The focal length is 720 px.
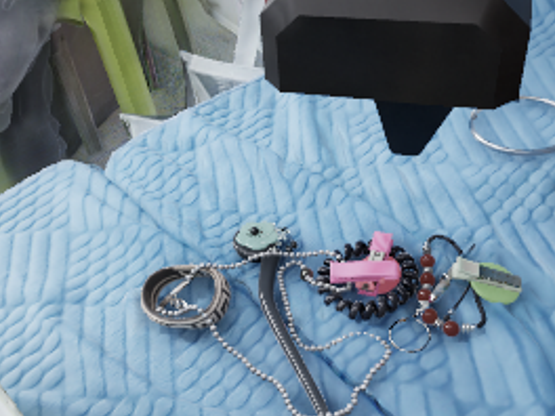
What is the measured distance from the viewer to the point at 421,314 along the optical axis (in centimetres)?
36.8

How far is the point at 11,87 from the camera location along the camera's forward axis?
2.431ft

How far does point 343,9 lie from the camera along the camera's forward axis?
16.3cm

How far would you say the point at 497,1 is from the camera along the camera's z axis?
0.157 meters

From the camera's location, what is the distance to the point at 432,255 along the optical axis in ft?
1.307

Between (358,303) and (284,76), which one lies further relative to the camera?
(358,303)

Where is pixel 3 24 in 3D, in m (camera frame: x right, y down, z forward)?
(-0.279, -0.187, 0.706)

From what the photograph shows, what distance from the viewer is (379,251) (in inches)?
15.63

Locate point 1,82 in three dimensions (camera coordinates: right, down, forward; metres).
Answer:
(-0.293, -0.133, 0.737)

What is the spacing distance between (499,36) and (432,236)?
0.256 meters

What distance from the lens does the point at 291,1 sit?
0.548 ft

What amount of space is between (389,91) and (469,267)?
0.224 m

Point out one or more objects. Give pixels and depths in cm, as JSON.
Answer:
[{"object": "pink hair clip", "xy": [354, 274], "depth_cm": 38.4}, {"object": "green hair clip", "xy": [484, 282], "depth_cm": 37.7}, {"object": "black hair stick", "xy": [286, 345], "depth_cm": 36.2}]

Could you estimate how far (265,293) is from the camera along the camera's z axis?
0.388m

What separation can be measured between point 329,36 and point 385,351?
0.744 feet

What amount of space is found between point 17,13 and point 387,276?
0.507m
